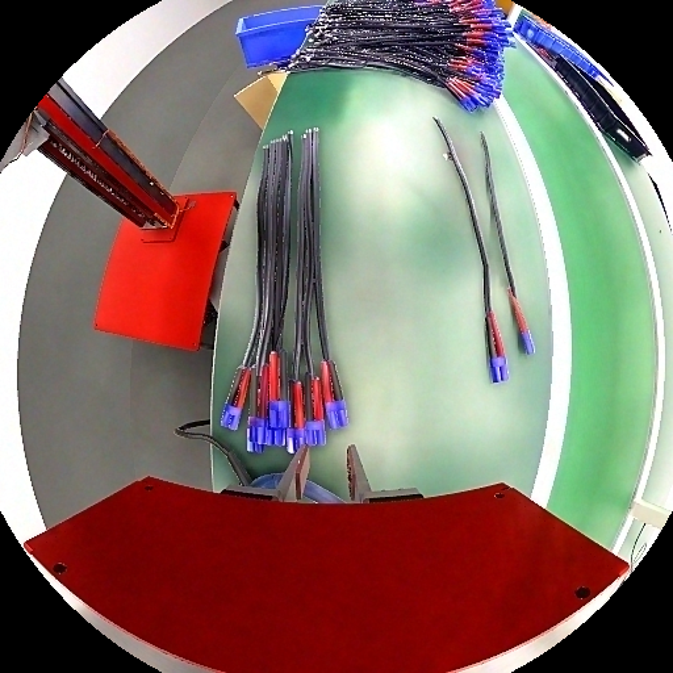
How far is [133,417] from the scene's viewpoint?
0.95 metres

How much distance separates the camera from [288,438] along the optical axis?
0.729ft

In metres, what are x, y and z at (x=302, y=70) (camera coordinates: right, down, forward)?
(-0.058, -0.459, 0.279)

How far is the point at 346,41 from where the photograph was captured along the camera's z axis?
0.26 metres

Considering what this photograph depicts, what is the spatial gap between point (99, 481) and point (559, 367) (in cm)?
198.4

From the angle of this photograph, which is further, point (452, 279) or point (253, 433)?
point (452, 279)

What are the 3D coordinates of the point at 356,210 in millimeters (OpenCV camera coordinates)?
(21, -132, 252)

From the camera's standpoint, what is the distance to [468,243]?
0.819 feet

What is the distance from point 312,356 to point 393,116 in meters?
0.34

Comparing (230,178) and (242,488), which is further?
(230,178)

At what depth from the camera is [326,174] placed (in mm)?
257

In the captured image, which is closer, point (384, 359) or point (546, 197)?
point (384, 359)

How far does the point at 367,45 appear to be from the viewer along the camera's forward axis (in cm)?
26.8

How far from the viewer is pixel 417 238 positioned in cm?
24.9

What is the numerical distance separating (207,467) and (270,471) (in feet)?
3.19

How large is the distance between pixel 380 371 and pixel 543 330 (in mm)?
208

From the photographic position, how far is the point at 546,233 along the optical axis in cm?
25.3

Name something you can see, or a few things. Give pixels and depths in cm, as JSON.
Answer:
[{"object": "connector cable", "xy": [256, 426], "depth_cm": 21.4}, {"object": "black cable", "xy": [485, 266], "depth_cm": 24.3}]
